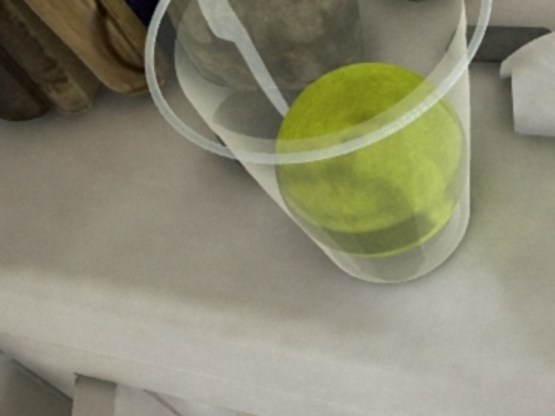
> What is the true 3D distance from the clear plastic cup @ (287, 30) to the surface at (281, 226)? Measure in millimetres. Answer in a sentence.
The actual distance between the clear plastic cup @ (287, 30) and the surface at (281, 226) is close to 83 mm.
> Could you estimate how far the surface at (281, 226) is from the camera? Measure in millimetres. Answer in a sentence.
Judging by eye, the surface at (281, 226) is 336 mm from the camera.
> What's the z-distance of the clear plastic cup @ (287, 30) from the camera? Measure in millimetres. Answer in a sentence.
The clear plastic cup @ (287, 30) is at a depth of 285 mm.
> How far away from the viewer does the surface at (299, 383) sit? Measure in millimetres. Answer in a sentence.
Measured from the camera, the surface at (299, 383) is 358 mm away.
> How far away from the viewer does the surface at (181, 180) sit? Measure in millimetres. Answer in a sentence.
The z-distance from the camera to the surface at (181, 180) is 364 mm.
